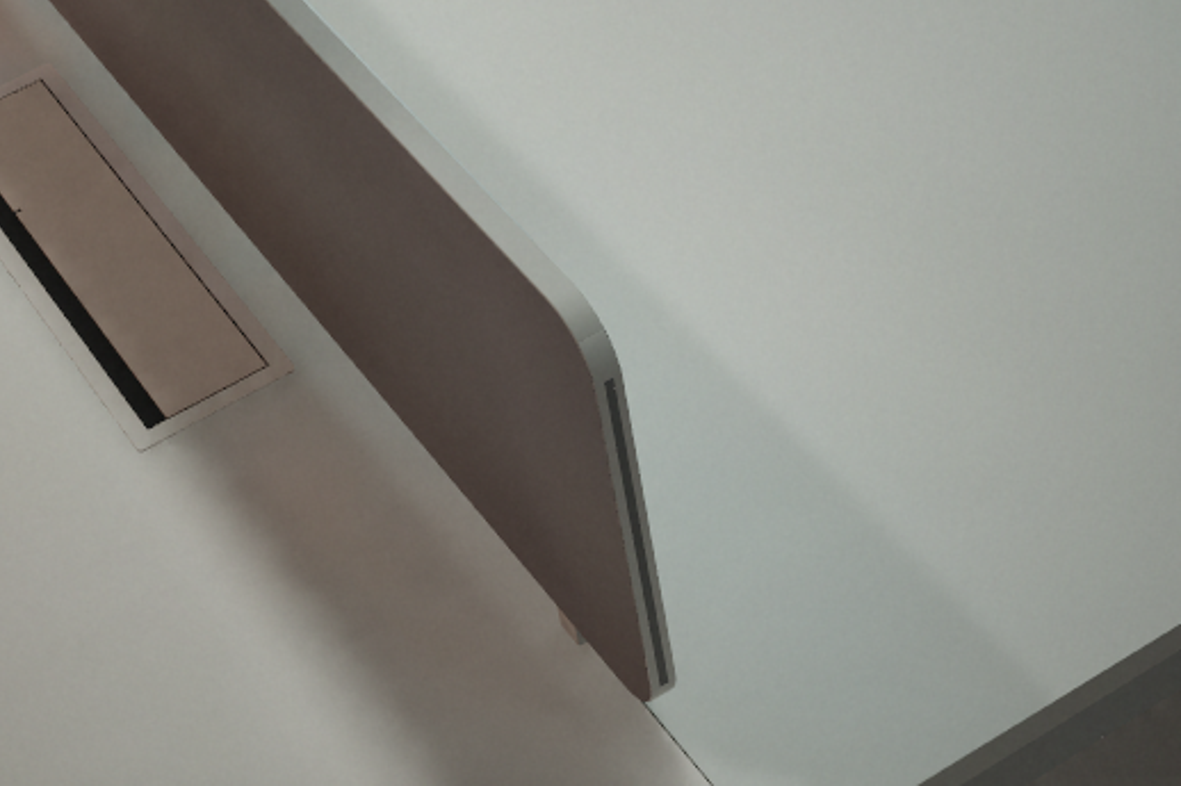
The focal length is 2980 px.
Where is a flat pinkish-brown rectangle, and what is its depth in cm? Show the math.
Position in the image: (178, 310)
Edges: (63, 278), (147, 215)
Span in the image = √((147 − 63)² + (278 − 215)²) = 105 px
True span ≈ 7.7 cm
Distance from the camera = focal length × true span ÷ span in the image = 2980 × 7.7 ÷ 105 = 218.5 cm
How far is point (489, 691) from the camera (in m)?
1.75
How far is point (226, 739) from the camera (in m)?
1.76
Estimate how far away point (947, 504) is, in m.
1.80
